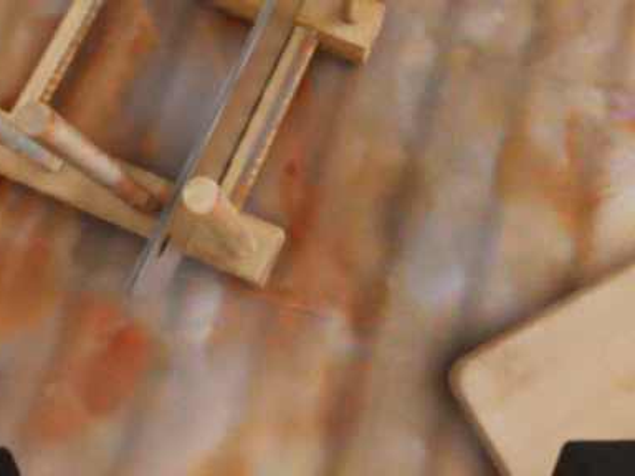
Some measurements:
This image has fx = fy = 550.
Who's closer to the camera, the kitchen knife at (166,245) or the spot at (55,359)?
Answer: the kitchen knife at (166,245)
If I'm looking through this camera, how far away is the spot at (313,252)?
Answer: 238 mm
how far away is the spot at (609,319) from the camera in this shot
Answer: 215 mm
Guess how far the spot at (111,40) is from the lens.
Answer: 256 mm
How far apart, point to point, are the spot at (607,273) and the kitchen knife at (166,245)?
Answer: 183 mm
Please report the distance between the lens and the spot at (607,273).
Answer: 232 mm
Would the spot at (569,71) be more than 400 mm from the camera in this shot?
Answer: no
